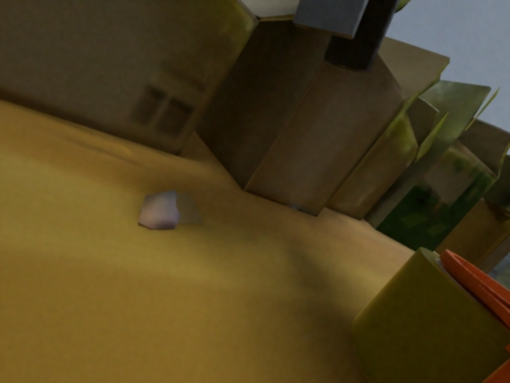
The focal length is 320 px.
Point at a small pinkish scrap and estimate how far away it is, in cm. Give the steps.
Position in the image: (178, 208)
Edge pixels: (165, 191), (172, 229)
Apparent span = √((172 − 165)² + (229 − 191)²) = 39 px
Real span ≈ 1.7 cm
Distance from the camera = focal length × real span / apparent span = 320 × 1.7 / 39 = 13.9 cm
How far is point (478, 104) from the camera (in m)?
0.418
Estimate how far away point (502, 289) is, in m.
0.157
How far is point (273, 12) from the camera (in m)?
0.208
